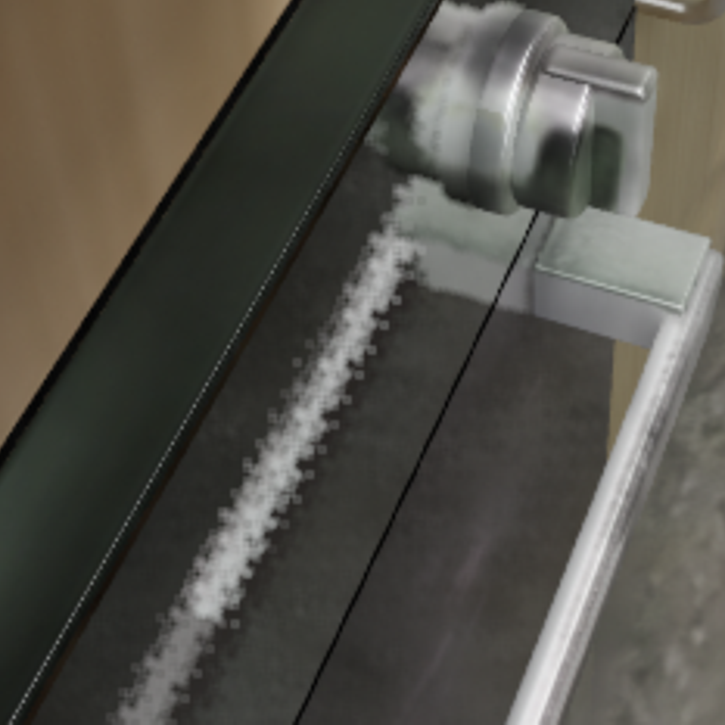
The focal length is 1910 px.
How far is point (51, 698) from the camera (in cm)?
26.2
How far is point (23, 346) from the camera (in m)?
0.282
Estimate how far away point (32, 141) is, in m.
0.269
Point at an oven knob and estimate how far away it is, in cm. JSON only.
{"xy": [536, 91], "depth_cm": 39.7}
